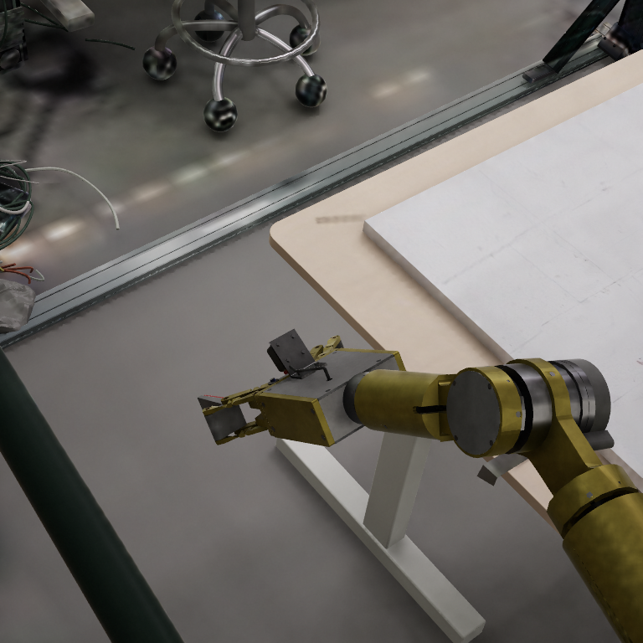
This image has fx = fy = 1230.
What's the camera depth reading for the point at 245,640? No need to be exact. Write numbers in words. one hundred eighty-five centimetres
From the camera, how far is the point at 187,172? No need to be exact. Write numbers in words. two hundred fifty-four centimetres
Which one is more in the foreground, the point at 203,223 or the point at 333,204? the point at 333,204
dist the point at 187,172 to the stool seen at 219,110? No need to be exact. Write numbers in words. fifteen centimetres
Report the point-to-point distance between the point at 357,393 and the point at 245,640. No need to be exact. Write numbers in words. one hundred two centimetres
